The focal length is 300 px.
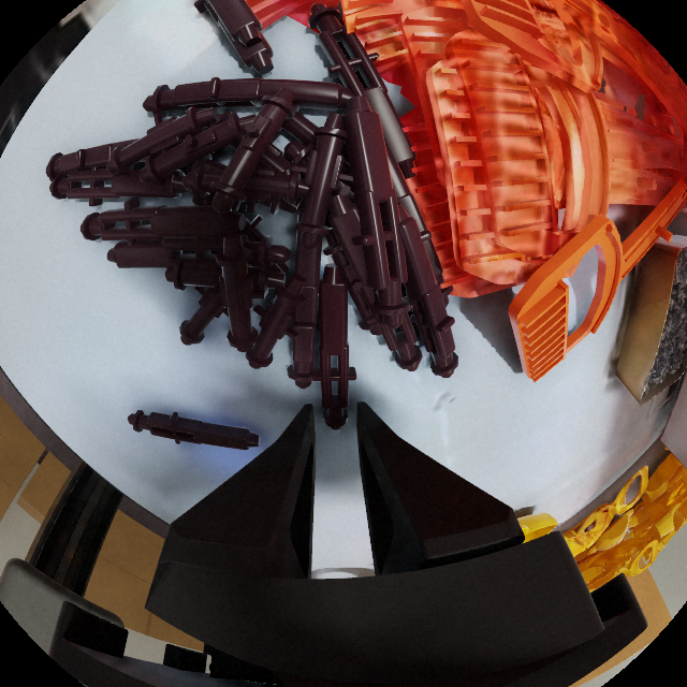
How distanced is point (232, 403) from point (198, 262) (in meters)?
0.061

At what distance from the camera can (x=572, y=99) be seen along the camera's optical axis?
0.047m

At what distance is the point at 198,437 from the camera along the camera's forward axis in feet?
0.369

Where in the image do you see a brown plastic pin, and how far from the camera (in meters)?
(333,278), 0.085 meters

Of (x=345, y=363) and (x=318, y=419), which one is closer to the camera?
(x=345, y=363)

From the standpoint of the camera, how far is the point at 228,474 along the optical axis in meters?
0.136

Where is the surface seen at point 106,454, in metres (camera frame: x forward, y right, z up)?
(0.129, -0.142, -0.067)

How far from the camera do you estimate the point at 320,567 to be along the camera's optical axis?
207 millimetres

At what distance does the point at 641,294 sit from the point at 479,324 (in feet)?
0.332

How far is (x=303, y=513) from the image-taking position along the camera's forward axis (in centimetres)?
8.5

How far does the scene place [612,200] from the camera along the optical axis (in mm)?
63

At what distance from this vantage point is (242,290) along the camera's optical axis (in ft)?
0.246

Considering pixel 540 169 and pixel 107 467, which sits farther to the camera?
pixel 107 467

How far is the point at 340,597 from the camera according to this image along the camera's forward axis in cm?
3.0

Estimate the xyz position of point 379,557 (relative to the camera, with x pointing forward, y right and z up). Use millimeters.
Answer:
(76, 11, -67)

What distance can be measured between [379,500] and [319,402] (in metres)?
0.045

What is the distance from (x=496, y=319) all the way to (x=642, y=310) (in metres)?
0.094

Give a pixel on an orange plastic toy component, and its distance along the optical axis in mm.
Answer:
(470, 256), 70 mm
